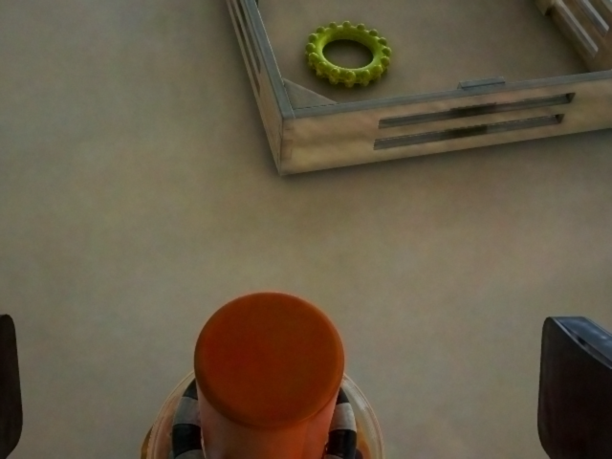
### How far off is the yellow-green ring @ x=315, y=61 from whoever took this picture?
523 mm

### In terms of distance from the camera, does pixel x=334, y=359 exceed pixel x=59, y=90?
no

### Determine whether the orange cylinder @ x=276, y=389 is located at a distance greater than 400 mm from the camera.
no

